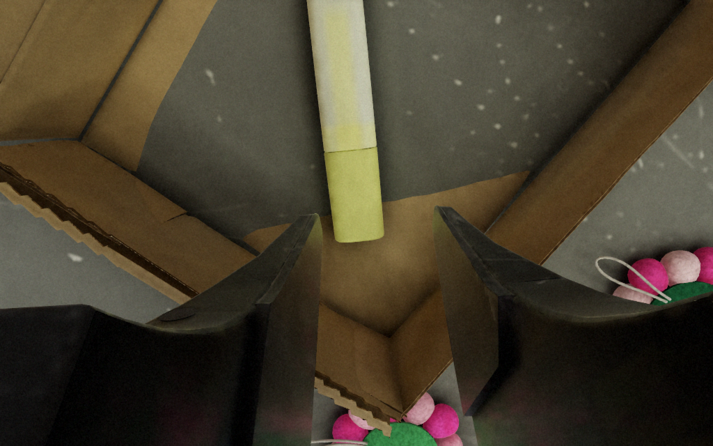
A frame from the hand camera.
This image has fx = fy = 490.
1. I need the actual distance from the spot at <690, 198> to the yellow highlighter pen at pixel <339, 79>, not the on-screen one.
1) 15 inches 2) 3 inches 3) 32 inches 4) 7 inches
4
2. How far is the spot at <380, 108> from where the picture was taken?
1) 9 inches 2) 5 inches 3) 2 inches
1
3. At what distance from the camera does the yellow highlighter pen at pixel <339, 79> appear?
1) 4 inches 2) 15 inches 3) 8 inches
3
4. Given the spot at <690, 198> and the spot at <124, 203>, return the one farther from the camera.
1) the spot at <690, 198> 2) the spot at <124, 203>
1
